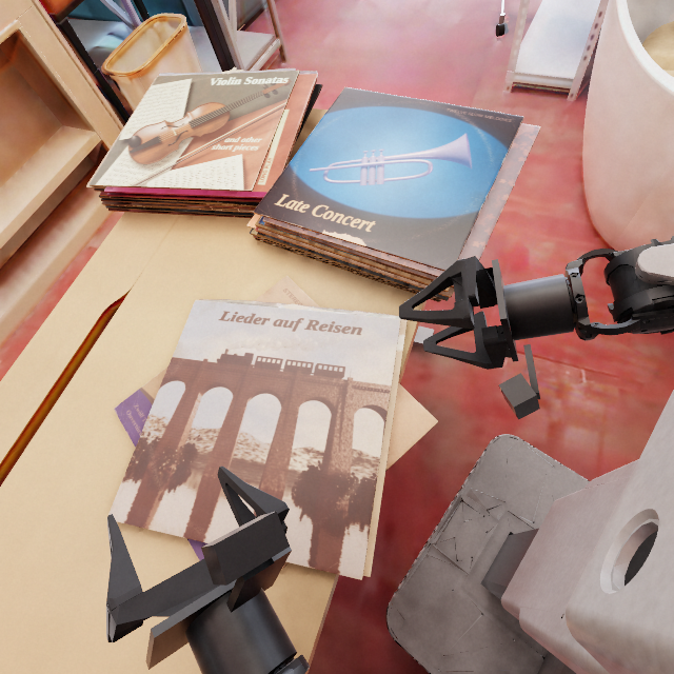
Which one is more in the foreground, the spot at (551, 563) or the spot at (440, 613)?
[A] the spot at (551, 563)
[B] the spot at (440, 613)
[A] the spot at (551, 563)
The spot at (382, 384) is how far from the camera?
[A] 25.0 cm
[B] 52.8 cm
[B] 52.8 cm
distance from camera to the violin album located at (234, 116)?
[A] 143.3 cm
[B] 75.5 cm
[B] 75.5 cm
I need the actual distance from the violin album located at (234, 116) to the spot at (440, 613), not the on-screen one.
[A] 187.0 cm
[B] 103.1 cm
[B] 103.1 cm
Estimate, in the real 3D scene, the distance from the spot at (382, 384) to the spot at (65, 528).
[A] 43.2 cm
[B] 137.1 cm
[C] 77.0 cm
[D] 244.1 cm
[A] 43.2 cm
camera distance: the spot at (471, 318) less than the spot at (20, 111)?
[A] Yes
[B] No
[A] Yes
